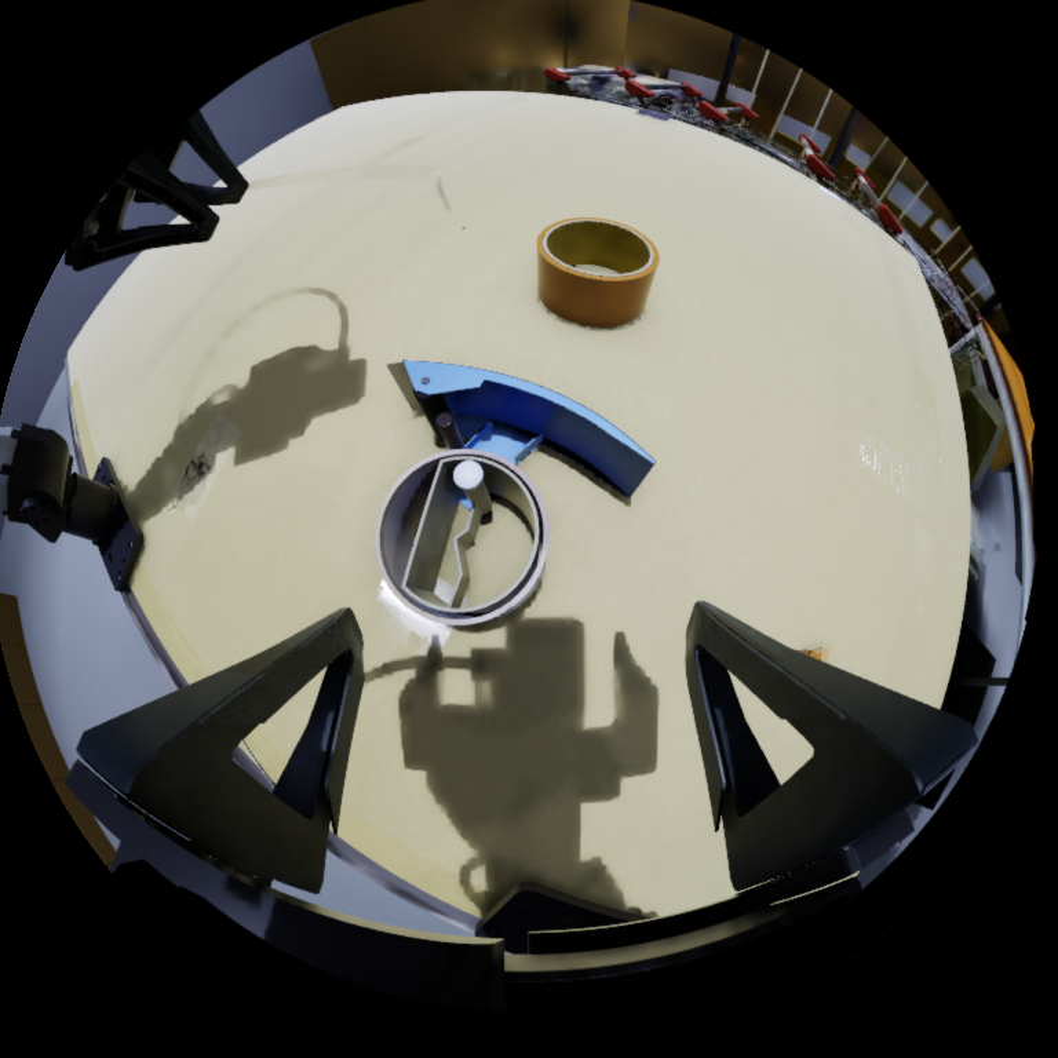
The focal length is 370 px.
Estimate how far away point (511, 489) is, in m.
0.191
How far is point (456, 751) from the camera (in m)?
0.186
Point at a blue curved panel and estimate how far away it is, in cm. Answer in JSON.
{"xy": [485, 419], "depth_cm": 23.1}
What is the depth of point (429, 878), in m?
0.163
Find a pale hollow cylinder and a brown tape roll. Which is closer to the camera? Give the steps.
Pale hollow cylinder: pixel (394, 529), depth ~ 18.4 cm
Brown tape roll: pixel (579, 245), depth ~ 24.7 cm
Comparison: 18.4 < 24.7
Closer to the camera: pale hollow cylinder
